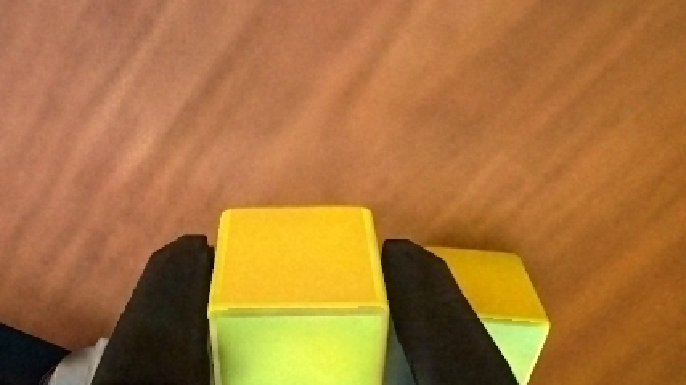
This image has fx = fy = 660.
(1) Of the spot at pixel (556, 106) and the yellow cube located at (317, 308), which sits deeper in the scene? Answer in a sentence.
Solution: Depth comparison of the spot at pixel (556, 106) and the yellow cube located at (317, 308): the farther is the spot at pixel (556, 106).
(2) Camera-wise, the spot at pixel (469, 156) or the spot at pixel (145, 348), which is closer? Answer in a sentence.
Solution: In the comparison between the spot at pixel (469, 156) and the spot at pixel (145, 348), the closer to the camera is the spot at pixel (145, 348).
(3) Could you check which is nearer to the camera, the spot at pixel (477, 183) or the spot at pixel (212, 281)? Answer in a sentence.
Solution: Of the spot at pixel (477, 183) and the spot at pixel (212, 281), the lower depth value goes to the spot at pixel (212, 281).
